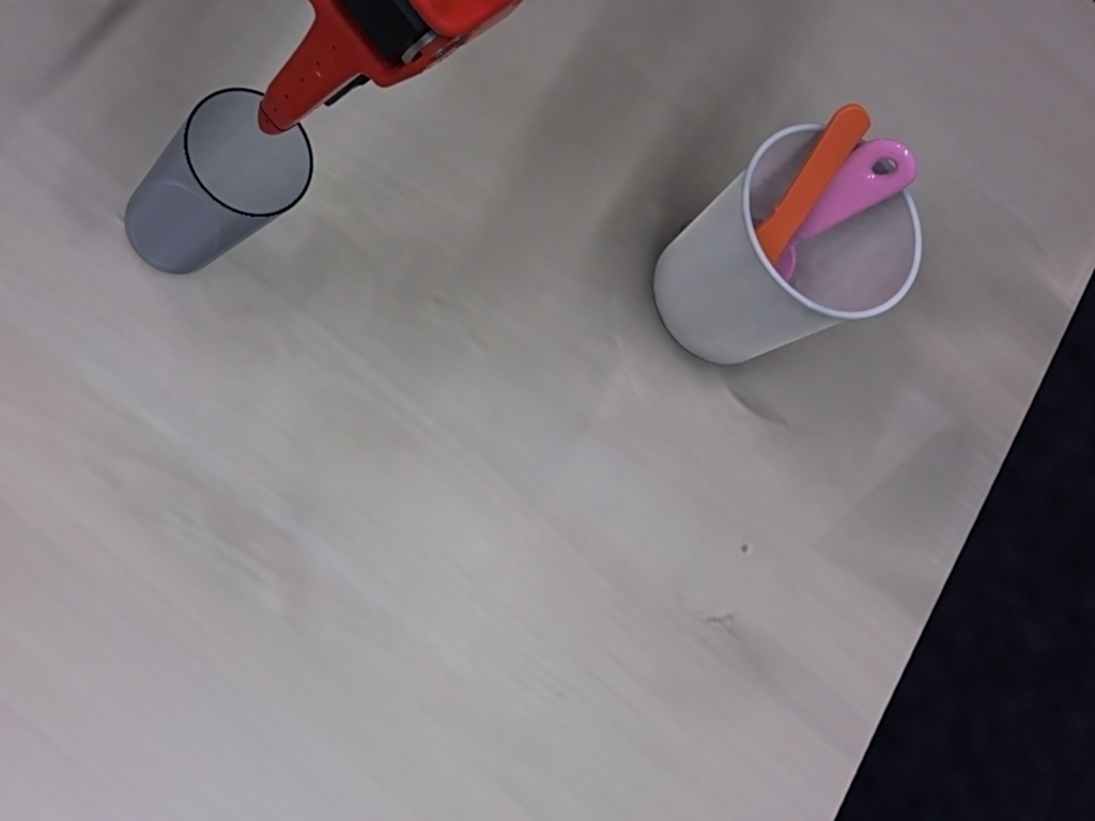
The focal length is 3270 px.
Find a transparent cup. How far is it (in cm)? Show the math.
Position in the image: (203, 165)
Endpoints: (165, 148), (266, 224)
Apparent size = sqrt((266 - 165)**2 + (224 - 148)**2) = 126 px
Real size ~ 4.2 cm
Distance from the camera = focal length * real size / apparent size = 3270 * 4.2 / 126 = 109.0 cm
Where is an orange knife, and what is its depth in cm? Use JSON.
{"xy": [824, 150], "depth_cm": 115.4}
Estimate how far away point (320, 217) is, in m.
1.15
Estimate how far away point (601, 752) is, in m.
1.13
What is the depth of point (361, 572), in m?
1.11
